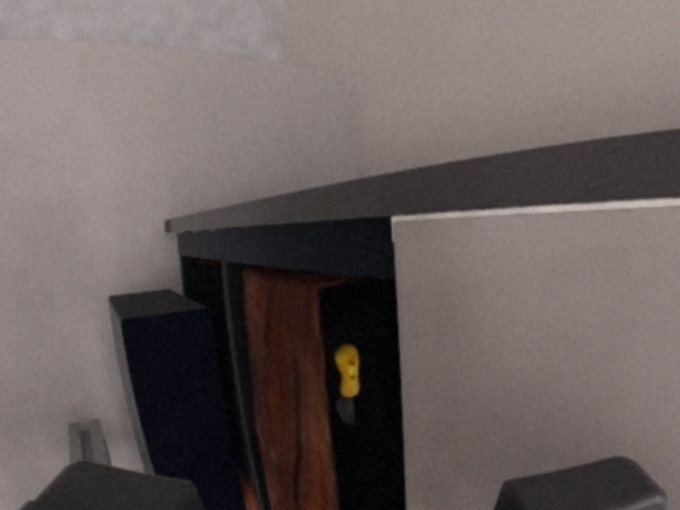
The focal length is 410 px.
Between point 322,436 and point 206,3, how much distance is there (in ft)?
2.472

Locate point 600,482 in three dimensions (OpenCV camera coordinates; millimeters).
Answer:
(31, 28, 37)

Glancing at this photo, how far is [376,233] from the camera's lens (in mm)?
171

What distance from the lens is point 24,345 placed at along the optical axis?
1.129ft

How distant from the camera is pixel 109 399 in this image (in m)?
0.401

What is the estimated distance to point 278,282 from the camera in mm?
266

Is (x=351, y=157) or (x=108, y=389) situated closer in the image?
(x=108, y=389)

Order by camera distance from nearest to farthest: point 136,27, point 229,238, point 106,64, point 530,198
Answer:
point 530,198, point 229,238, point 106,64, point 136,27

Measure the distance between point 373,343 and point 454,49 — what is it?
34.6 cm

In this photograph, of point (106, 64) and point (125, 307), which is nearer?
point (125, 307)

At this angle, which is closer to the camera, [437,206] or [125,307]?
[437,206]

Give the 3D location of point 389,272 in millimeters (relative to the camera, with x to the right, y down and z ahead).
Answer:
(20, 7, 167)

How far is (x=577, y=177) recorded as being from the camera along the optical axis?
86 mm

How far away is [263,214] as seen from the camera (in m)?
0.223

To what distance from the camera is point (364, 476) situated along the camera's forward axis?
39.6cm

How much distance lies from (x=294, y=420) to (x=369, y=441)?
0.164 meters

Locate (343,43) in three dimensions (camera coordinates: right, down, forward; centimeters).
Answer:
(0.1, -33.7, 59.6)

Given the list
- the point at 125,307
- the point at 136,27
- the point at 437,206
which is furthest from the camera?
the point at 136,27

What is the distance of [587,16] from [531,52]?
0.239 ft

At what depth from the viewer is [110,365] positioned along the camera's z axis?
40.3 centimetres

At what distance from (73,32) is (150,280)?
462 millimetres

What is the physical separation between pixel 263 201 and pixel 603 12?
352mm

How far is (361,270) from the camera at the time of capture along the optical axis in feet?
0.596
